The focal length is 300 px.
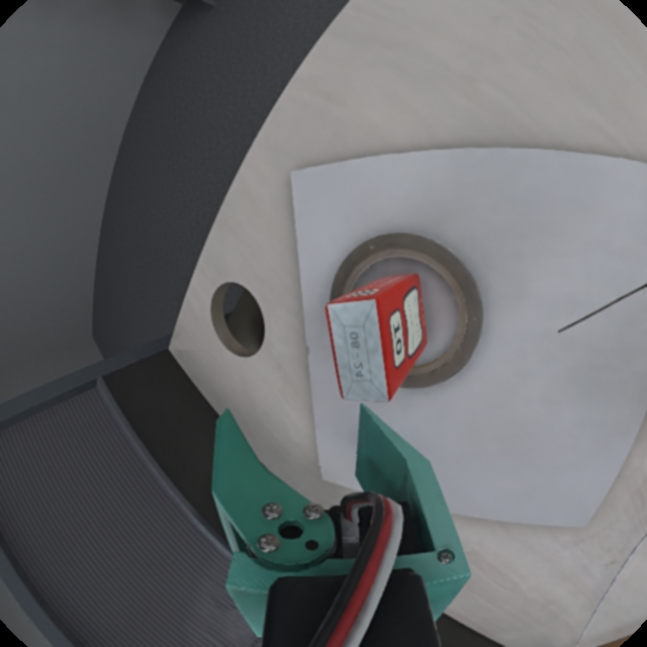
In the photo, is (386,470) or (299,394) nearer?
(386,470)

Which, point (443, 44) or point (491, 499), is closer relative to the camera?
point (443, 44)

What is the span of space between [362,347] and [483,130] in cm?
15.7

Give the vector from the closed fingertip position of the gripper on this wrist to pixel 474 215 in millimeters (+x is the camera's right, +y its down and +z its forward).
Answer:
(90, -115, 33)

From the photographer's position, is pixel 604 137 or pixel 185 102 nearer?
pixel 604 137

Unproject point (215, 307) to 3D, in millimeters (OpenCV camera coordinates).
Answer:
(-119, -17, 320)

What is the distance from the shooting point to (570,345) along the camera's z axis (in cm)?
14.6

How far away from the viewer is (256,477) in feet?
0.242

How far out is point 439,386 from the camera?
0.200 meters

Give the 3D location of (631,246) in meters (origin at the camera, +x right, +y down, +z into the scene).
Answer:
(0.184, -0.046, 0.109)

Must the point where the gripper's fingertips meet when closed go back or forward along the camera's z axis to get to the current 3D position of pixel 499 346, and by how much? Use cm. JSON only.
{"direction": "forward", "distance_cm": 4.6}

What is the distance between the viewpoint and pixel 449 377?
18.9cm

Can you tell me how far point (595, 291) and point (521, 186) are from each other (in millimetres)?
79

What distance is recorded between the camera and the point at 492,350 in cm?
17.4

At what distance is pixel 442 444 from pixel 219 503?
194mm

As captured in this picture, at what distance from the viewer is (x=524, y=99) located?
4.84 inches

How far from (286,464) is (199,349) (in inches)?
6.77

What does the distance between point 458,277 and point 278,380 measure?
0.633ft

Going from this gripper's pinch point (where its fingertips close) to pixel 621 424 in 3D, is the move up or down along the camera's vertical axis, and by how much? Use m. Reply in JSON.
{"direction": "down", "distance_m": 0.021}

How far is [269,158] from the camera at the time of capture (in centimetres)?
22.6

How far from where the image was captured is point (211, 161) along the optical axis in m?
1.184

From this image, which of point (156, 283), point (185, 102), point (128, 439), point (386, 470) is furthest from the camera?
point (156, 283)

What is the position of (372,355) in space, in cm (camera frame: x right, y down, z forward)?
(2.2, 1.4, 13.3)

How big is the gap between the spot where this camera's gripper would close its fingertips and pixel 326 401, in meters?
0.130

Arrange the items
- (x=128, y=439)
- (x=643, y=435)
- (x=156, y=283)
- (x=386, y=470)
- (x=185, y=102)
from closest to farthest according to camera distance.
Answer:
(x=386, y=470) → (x=643, y=435) → (x=128, y=439) → (x=185, y=102) → (x=156, y=283)

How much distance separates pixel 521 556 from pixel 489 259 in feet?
1.013

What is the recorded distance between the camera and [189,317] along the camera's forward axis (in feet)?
1.108
